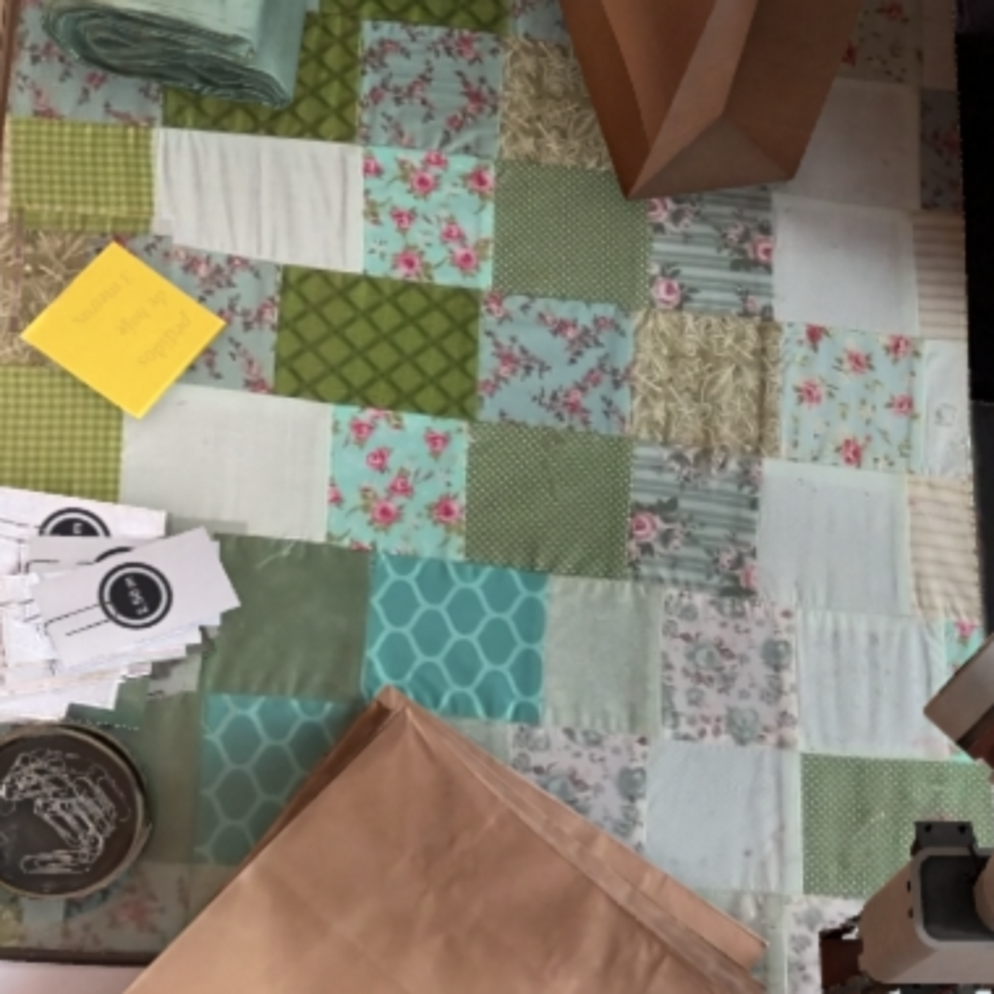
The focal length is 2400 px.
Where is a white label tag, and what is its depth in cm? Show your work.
Location: (87, 597)
Edge pixels: (44, 627), (221, 566)
Apparent size = sqrt((221 - 44)**2 + (627 - 566)**2) = 187 px
Actual size ~ 9.3 cm
Depth = focal length * actual size / apparent size = 2400 * 9.3 / 187 = 119.4 cm
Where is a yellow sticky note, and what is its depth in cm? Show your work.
Location: (126, 304)
Edge pixels: (65, 288), (183, 374)
Apparent size = sqrt((183 - 65)**2 + (374 - 288)**2) = 146 px
Actual size ~ 7.8 cm
Depth = focal length * actual size / apparent size = 2400 * 7.8 / 146 = 128.2 cm
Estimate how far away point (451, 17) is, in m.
1.38
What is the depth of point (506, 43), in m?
1.38
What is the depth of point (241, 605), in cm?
123.5
